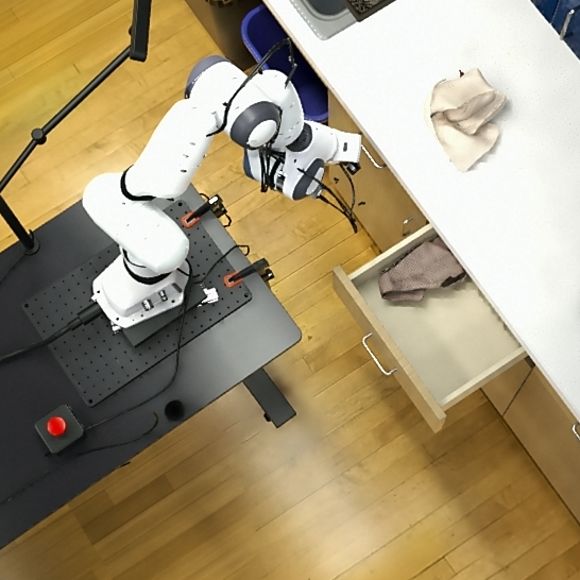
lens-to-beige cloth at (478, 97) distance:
2.94m.
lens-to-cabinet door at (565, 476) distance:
3.29m.
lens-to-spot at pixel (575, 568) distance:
3.50m.
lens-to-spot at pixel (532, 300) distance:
2.85m.
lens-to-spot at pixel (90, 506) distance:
3.59m.
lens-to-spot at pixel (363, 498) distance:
3.57m.
